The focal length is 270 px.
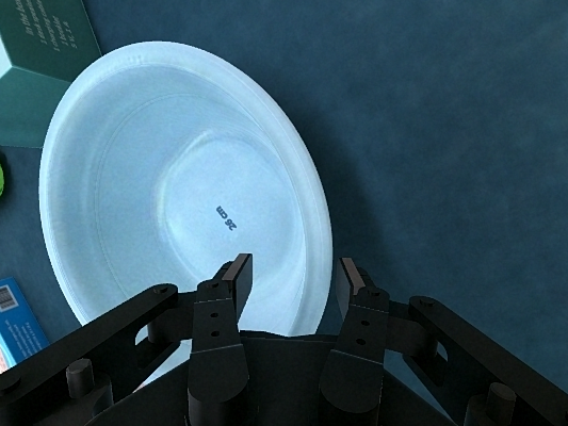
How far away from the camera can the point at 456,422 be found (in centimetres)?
7.9

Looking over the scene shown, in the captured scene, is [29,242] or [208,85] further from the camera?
[29,242]

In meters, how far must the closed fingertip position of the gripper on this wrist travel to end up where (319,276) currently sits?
0.01

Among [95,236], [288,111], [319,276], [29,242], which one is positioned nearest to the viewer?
[319,276]

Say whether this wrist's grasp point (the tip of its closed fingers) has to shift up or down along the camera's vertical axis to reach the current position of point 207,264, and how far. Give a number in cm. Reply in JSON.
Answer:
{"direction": "down", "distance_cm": 2.2}

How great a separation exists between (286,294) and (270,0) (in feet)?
0.81

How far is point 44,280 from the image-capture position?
43.2 centimetres

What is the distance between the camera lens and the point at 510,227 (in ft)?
0.63

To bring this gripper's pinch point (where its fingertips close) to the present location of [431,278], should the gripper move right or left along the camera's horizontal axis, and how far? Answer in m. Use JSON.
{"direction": "right", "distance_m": 0.114}

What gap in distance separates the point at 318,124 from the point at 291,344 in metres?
0.19

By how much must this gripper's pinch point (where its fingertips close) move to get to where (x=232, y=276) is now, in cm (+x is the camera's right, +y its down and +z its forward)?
(-2.8, -0.6, -2.9)

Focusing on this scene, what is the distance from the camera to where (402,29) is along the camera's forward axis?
197mm

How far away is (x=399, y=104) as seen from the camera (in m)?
0.21

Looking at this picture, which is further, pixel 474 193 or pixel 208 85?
pixel 474 193

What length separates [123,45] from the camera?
0.29 metres

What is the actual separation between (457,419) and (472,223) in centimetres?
16.1

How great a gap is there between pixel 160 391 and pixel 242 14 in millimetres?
278

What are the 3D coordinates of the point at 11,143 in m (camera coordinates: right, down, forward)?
(-0.328, -0.084, 0.339)

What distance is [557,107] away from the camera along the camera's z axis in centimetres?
17.2

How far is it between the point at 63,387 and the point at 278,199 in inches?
7.89

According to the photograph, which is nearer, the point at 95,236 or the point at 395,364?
the point at 395,364

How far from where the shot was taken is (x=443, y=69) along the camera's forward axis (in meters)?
0.19

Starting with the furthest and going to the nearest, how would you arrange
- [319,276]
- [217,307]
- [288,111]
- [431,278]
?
1. [288,111]
2. [431,278]
3. [319,276]
4. [217,307]

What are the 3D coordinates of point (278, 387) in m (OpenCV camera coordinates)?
(-0.001, 0.041, 0.064)

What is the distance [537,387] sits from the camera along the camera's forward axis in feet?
0.21

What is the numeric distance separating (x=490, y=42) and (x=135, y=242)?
1.135 feet

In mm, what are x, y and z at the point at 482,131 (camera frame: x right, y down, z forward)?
(140, -57, 190)
